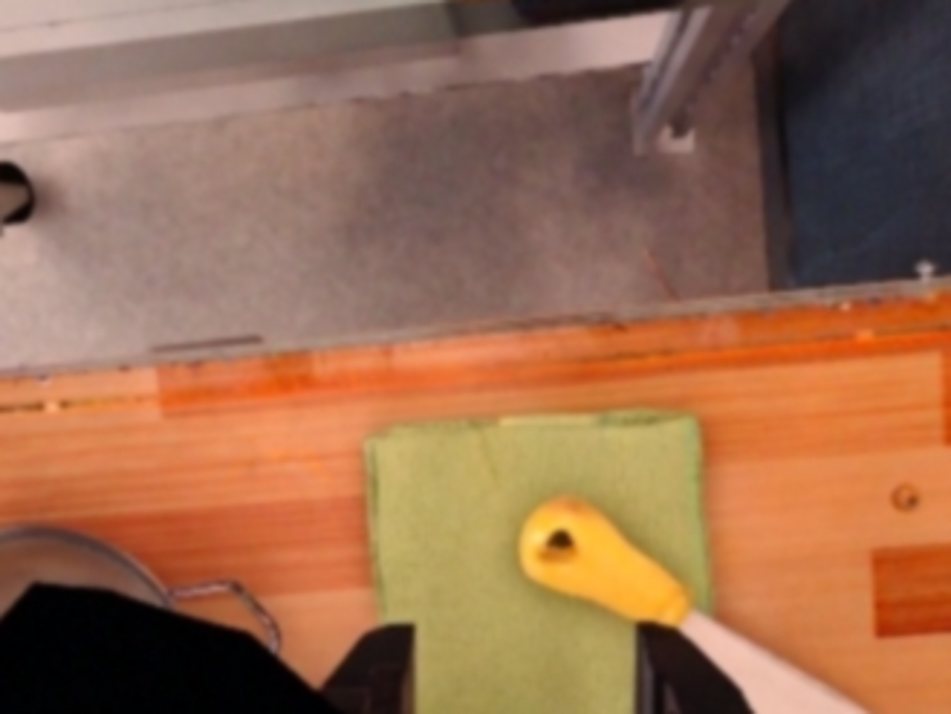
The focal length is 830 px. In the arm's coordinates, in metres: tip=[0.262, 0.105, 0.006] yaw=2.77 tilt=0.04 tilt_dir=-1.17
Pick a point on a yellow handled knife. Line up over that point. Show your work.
Yellow handled knife: pixel (651, 599)
Spot straight below the gripper: (530, 576)
Gap right in the picture ≈ 0.037 m
Gap up in the picture ≈ -0.003 m
Picture right, in the arm's axes = (cos(yaw), sin(yaw)) = (cos(2.77), sin(2.77)) = (-0.932, 0.363)
Picture up, in the arm's axes = (-sin(yaw), cos(yaw)) = (-0.363, -0.932)
Move = gap right × picture right + gap up × picture up = 0.037 × (-0.932, 0.363) + (-0.003) × (-0.363, -0.932) = (-0.033, 0.016) m
New position = tip + move = (0.262, 0.105) + (-0.033, 0.016) = (0.229, 0.121) m
Length of the move = √((-0.033)² + 0.016²) = 0.037 m
Already lined up (within 0.02 m)? 0.037 ≥ 0.02, so no
